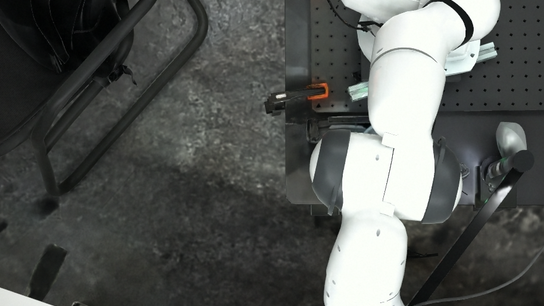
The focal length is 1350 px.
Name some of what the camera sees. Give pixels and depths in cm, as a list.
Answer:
- black chair (25,89): 272.1 cm

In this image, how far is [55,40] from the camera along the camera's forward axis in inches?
99.42

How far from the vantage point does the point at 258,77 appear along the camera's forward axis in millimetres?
3211

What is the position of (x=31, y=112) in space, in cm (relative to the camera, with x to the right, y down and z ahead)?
(-48.3, -8.1, 271.5)

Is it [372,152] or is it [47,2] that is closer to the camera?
[372,152]

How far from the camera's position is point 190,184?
3.180 metres

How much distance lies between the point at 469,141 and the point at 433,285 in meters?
0.380

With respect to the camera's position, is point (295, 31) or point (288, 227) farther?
point (288, 227)

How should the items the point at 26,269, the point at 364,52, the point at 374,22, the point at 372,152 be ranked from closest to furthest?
the point at 372,152 → the point at 374,22 → the point at 364,52 → the point at 26,269

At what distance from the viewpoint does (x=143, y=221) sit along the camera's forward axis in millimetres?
3169

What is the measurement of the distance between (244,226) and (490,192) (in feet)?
2.868

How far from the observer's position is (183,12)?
10.571 feet

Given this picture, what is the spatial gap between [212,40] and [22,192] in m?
0.574

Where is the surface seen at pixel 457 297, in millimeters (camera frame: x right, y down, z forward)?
(295, 231, 2150)

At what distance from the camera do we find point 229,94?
126.17 inches

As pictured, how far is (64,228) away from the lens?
10.375ft

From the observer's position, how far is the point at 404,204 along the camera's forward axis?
1884mm

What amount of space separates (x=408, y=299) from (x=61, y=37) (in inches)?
42.39
